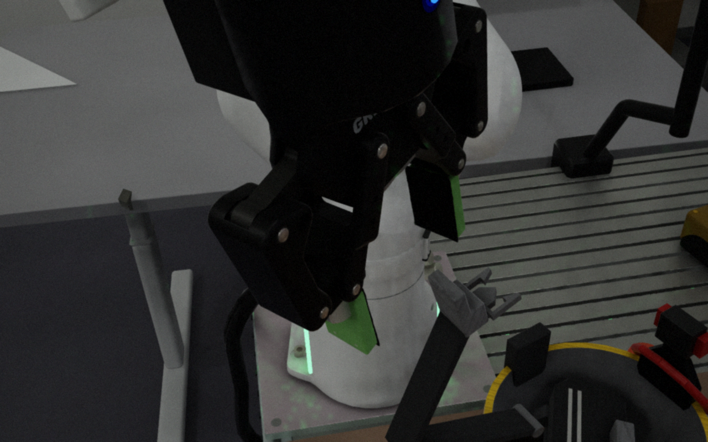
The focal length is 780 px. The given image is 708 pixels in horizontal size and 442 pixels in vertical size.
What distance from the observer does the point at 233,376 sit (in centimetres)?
100.2

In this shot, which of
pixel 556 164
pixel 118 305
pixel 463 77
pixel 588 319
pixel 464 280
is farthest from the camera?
pixel 118 305

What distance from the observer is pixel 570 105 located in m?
1.325

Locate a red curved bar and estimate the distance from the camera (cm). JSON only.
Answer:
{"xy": [696, 395], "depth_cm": 54.9}

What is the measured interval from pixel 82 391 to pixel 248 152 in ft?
3.013

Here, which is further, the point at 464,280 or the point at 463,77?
the point at 464,280

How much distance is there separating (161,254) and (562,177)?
54.91 inches

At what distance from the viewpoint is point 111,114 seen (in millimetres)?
1364

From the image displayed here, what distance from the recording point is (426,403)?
403 mm

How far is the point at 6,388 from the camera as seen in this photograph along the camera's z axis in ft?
6.101

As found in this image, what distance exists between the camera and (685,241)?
1000 millimetres

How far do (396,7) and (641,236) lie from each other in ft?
2.941

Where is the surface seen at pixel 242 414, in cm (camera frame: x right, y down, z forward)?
(-15.5, 26.9, 108.1)

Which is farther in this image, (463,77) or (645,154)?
(645,154)

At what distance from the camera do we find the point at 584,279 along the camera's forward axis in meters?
0.971

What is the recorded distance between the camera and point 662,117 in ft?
3.112

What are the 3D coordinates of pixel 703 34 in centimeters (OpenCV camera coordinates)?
(38.5, -20.6, 85.7)
